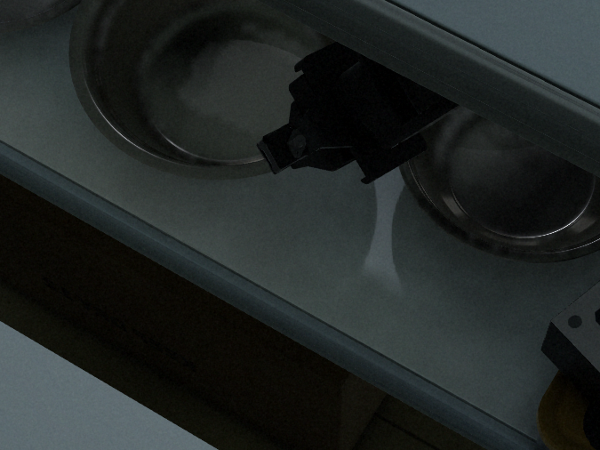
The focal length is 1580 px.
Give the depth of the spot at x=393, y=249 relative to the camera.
128cm
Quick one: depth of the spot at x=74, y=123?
133cm
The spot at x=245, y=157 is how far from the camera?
129cm
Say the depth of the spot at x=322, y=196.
130cm
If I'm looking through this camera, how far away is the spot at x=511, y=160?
131cm
